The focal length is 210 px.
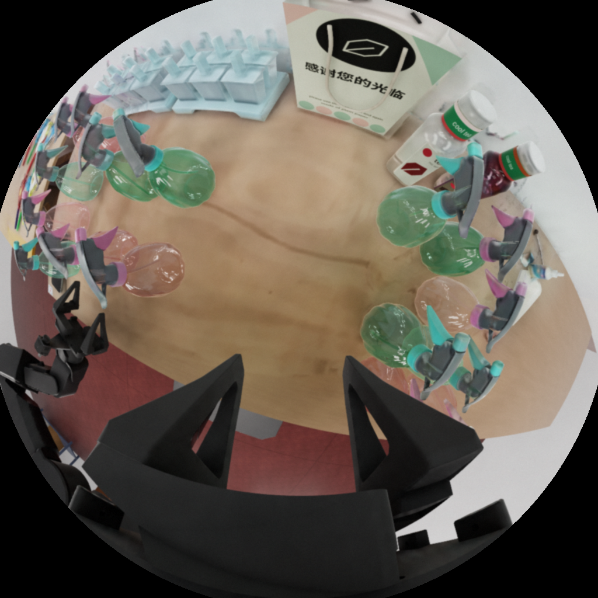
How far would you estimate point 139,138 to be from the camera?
14.0cm

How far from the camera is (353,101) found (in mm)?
203

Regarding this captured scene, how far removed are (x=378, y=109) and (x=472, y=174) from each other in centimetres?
18.2

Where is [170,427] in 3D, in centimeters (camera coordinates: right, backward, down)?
(-3.3, -4.1, 3.3)

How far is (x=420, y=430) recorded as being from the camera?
1.61 inches

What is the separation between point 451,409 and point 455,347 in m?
0.139

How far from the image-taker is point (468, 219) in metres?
0.147

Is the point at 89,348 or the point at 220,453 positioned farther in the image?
the point at 89,348

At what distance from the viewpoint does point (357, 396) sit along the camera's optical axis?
93 mm

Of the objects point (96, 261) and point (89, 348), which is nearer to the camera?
point (96, 261)

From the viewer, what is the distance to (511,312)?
5.97 inches

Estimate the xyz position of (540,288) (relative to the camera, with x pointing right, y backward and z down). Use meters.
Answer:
(0.655, -0.312, -0.028)

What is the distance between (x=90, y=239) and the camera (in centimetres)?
14.5

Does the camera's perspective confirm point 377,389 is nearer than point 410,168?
Yes

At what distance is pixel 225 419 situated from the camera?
0.275 feet

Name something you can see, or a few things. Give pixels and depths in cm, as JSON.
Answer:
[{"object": "light blue ice pop mold", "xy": [202, 79], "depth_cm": 18.0}, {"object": "paper gift bag", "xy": [360, 66], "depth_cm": 12.4}, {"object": "clear plastic bottle", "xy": [451, 124], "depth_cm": 12.9}, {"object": "green spray bottle", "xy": [175, 185], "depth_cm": 21.6}]

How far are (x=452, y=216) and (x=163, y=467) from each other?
271 mm

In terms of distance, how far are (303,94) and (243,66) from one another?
10.4cm
